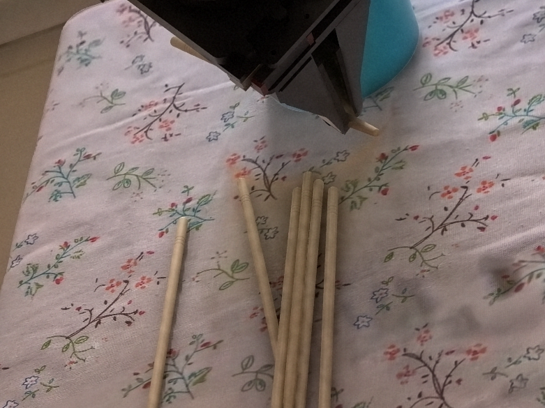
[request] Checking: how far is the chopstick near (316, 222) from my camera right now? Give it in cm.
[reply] I'd estimate 81.1 centimetres.
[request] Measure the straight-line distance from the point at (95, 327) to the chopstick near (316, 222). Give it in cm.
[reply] Estimated: 13.5 centimetres.
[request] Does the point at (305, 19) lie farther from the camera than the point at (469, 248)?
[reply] no
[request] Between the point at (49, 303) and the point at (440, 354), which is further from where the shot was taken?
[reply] The farther one is the point at (49, 303).
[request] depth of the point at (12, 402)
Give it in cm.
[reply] I'd estimate 80.3 centimetres.
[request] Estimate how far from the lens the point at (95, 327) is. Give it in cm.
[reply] That's 82.8 centimetres.
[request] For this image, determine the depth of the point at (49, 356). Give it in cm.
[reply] The depth is 82.3 centimetres.
